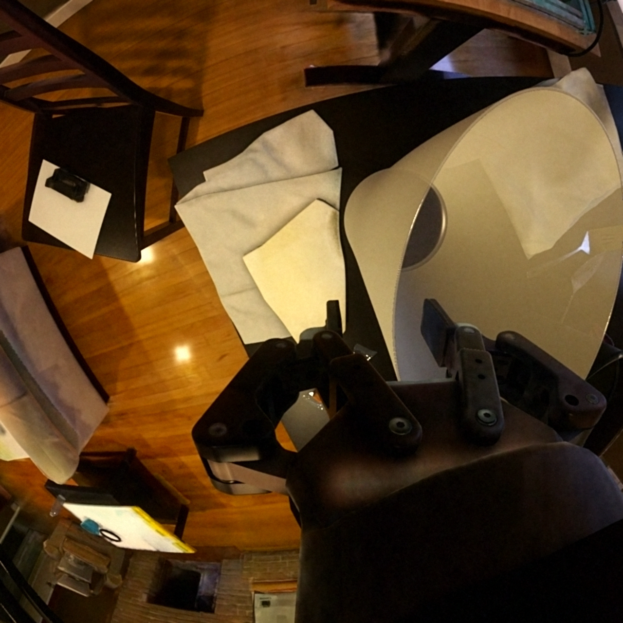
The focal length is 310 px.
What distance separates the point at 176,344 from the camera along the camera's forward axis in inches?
54.92

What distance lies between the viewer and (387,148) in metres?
0.40

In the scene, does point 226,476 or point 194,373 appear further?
point 194,373

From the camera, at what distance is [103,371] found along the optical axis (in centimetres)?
146.6

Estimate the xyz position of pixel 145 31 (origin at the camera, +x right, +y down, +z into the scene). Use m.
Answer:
(-0.689, -1.159, 0.788)

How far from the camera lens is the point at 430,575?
26mm

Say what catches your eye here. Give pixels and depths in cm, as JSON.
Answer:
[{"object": "white towel", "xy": [258, 213], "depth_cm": 42.2}, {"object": "dark brown chair", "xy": [114, 141], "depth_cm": 61.2}]

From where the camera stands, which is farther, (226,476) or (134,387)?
(134,387)

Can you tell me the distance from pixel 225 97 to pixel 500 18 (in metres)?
0.97

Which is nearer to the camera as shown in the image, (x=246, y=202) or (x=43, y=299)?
(x=246, y=202)

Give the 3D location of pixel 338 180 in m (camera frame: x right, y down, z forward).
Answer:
(0.038, -0.182, 0.408)

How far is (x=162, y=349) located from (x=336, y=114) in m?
1.36

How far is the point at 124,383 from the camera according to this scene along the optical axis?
1.50m

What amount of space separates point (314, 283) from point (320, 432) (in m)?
0.37

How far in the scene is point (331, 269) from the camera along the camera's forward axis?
44.8cm

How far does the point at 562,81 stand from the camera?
300 millimetres

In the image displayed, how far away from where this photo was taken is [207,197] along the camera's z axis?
39.2 centimetres

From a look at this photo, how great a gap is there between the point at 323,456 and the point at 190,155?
45.5 cm
